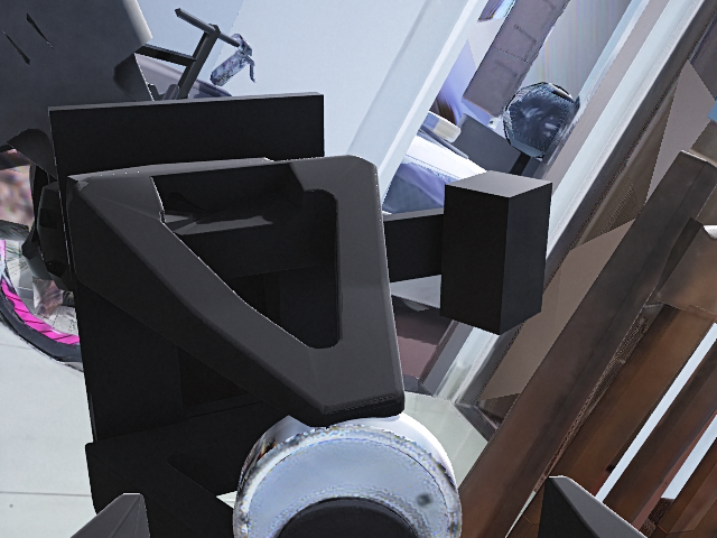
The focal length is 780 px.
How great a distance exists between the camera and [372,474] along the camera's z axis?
0.116m

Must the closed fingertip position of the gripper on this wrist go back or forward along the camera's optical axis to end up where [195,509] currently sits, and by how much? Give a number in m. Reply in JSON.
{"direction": "forward", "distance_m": 0.042}

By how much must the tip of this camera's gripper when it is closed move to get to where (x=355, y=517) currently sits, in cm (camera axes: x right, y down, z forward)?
(0.2, 0.2, 0.7)

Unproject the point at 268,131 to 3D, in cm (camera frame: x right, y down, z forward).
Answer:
(-2.2, -3.4, 19.5)

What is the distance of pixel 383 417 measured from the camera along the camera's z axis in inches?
4.61

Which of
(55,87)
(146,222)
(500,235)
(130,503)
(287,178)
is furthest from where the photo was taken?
(55,87)

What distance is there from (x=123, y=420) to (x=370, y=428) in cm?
8.9

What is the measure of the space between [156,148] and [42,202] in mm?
77

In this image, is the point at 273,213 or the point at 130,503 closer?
the point at 130,503

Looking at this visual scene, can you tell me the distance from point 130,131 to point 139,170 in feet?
0.060

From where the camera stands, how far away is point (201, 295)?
0.446 ft

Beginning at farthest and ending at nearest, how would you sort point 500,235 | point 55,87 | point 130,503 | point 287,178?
point 55,87
point 500,235
point 287,178
point 130,503

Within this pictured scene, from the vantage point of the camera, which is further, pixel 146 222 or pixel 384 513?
pixel 146 222

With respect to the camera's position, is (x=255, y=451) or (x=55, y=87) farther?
(x=55, y=87)

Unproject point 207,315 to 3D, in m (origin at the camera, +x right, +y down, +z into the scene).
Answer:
(-0.025, 0.008, 0.132)

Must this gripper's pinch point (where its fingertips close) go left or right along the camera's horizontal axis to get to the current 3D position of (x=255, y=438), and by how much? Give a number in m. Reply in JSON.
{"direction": "left", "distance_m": 0.021}

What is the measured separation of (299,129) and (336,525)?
110mm

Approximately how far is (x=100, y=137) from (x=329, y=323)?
7.0 centimetres

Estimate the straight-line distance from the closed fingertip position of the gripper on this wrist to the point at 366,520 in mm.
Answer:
8

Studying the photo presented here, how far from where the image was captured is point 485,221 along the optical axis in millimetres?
224

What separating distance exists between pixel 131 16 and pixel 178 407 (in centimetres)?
13.9

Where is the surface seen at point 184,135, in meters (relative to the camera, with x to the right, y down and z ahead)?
(-0.042, -0.032, 0.187)

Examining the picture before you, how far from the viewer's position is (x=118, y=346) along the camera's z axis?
0.575 feet

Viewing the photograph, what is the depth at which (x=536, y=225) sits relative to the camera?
9.13 inches

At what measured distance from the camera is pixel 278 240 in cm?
16.6

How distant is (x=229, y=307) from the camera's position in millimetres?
134

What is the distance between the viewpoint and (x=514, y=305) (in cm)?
23.4
